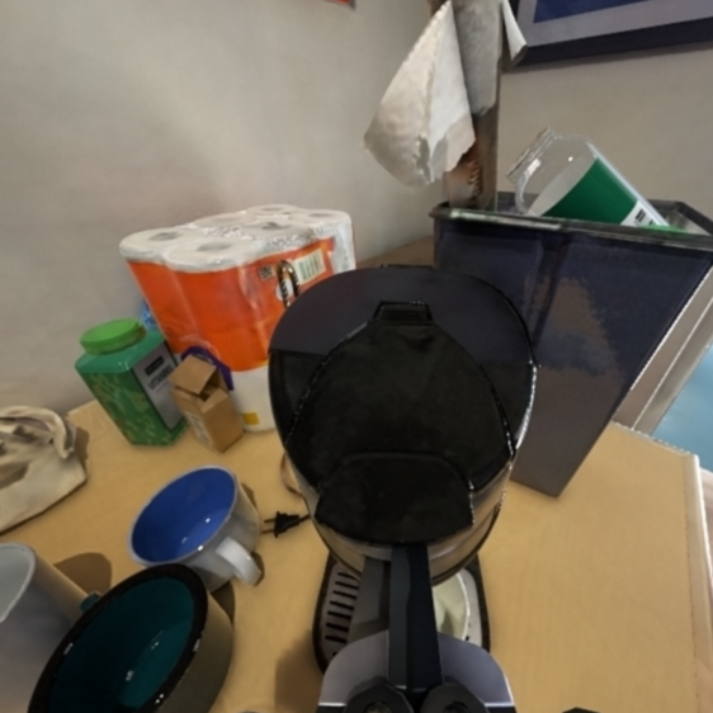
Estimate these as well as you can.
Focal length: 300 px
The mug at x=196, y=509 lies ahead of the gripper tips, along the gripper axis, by 11.1 inches.
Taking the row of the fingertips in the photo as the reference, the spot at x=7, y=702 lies below it.
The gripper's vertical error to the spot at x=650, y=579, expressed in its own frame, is 7.6 inches down.
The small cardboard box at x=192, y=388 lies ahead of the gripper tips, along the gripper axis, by 12.6 inches.
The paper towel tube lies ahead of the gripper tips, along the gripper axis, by 3.1 inches.
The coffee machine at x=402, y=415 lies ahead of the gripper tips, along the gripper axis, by 1.3 inches.
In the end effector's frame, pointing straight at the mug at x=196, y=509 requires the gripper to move down.
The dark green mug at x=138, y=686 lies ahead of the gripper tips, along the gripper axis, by 7.2 inches.
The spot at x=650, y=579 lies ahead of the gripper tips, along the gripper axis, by 9.8 inches.
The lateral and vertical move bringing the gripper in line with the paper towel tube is 0.8 inches to the right and 8.7 inches up.
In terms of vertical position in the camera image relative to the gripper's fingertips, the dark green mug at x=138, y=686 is further down.
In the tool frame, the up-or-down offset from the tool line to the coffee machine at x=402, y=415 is 1.6 inches up.
